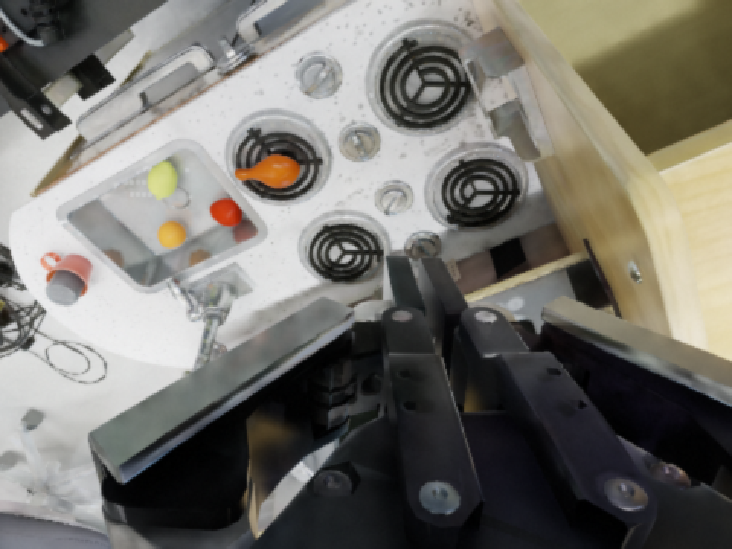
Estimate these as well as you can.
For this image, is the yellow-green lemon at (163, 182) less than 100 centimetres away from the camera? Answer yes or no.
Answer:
yes
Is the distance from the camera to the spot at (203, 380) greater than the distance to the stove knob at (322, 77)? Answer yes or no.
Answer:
no
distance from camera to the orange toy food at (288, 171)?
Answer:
63.8 centimetres
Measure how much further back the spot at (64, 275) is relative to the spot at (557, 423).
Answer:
65.3 centimetres
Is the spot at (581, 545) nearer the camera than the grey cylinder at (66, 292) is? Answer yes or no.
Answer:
yes
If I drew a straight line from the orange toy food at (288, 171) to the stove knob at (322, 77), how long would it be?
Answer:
11.6 centimetres
